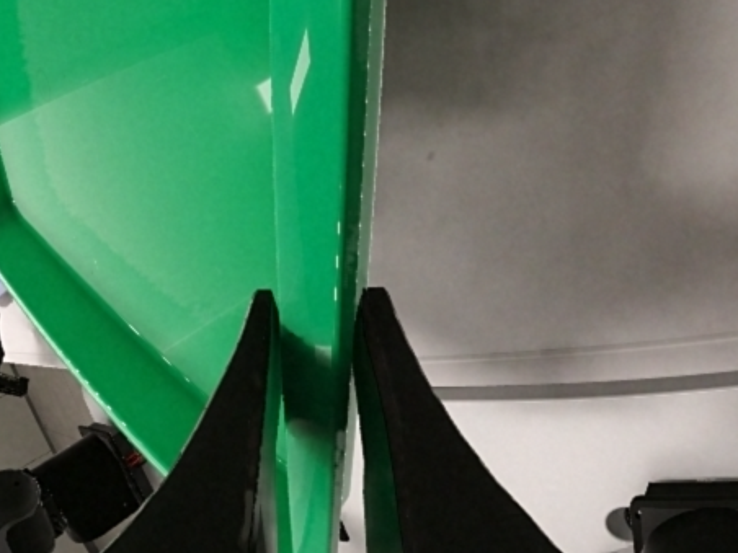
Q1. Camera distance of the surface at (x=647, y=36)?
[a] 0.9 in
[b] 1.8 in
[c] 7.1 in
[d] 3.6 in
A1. c

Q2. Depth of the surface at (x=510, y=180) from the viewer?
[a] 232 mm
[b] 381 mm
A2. a

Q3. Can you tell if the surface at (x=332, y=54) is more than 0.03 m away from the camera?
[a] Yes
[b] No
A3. a

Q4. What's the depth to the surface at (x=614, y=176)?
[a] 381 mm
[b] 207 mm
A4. b

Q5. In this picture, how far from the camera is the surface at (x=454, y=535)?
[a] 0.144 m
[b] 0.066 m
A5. b

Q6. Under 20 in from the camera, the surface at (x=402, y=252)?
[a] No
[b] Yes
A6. b

